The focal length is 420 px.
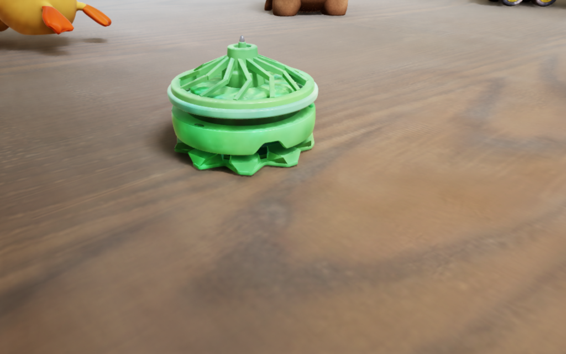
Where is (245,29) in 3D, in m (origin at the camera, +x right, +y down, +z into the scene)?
(-0.033, -0.129, 0.366)

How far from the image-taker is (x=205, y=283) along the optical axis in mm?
91

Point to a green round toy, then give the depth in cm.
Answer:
(244, 91), 12.6 cm

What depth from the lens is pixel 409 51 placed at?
0.295m

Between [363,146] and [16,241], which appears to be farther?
[363,146]

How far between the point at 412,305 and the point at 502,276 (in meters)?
0.024

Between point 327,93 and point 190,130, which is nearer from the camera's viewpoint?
point 190,130

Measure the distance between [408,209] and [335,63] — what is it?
0.167 m

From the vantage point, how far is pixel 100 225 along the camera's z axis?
0.357ft

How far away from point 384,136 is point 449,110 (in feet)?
0.154

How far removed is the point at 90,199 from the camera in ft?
0.393

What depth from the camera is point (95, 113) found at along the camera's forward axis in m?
0.181

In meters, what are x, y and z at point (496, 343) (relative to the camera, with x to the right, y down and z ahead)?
(0.040, 0.031, 0.078)

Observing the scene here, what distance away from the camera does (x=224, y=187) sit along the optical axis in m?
0.127

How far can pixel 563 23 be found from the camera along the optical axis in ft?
1.359

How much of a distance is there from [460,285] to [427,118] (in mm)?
105

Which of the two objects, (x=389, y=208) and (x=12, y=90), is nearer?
(x=389, y=208)

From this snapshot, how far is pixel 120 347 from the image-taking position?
7.6 centimetres
